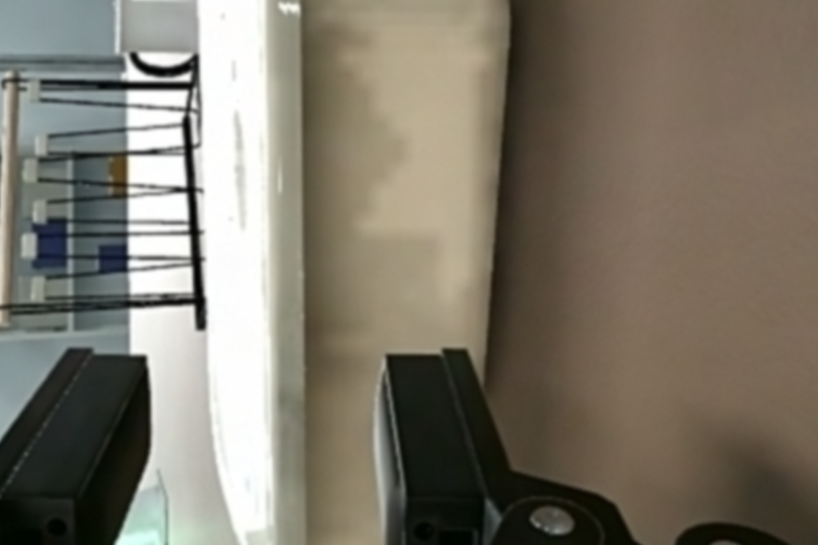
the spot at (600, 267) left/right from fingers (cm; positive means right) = +7
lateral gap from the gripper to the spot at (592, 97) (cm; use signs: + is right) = +7
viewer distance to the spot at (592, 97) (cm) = 21
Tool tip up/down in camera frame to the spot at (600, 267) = up
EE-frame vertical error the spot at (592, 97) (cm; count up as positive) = +5
